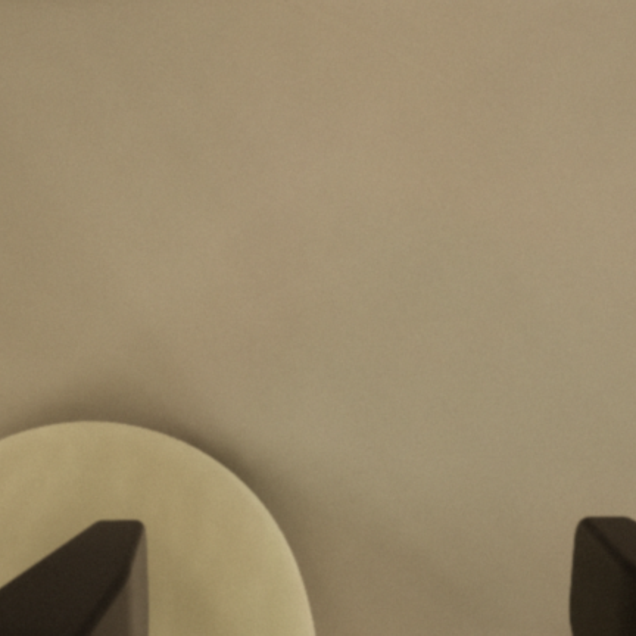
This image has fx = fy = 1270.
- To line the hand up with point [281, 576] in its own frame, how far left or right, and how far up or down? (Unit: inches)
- 0.2in to the left; 1.8in down
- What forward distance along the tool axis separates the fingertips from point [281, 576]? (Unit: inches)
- 3.3in
